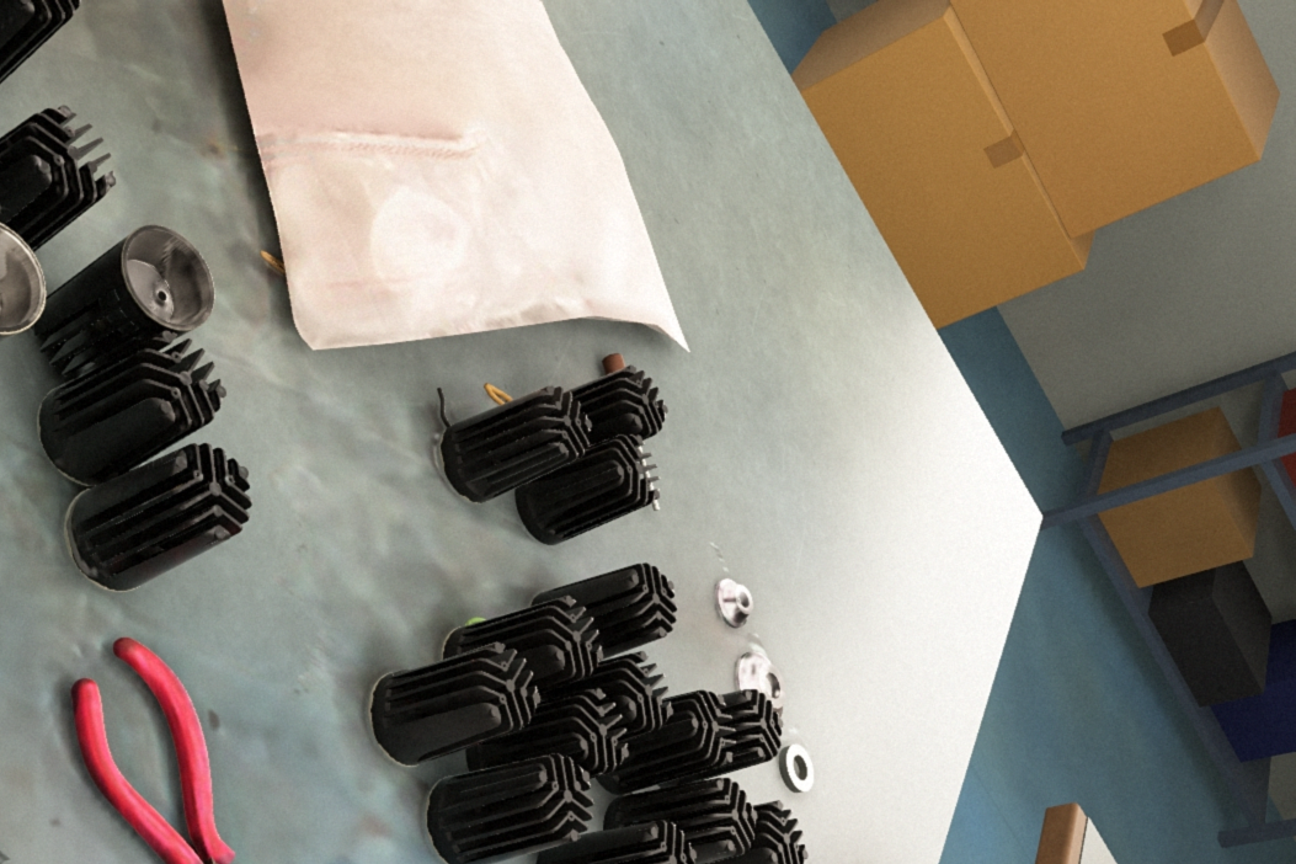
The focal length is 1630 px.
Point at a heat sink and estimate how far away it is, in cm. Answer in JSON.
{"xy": [548, 808], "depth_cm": 80.0}
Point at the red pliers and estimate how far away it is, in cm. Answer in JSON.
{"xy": [184, 724], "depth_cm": 72.4}
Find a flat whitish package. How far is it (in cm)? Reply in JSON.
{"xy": [361, 120], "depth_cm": 89.9}
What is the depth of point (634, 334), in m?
1.129
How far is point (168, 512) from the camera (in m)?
0.682
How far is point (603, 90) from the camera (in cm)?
120.1
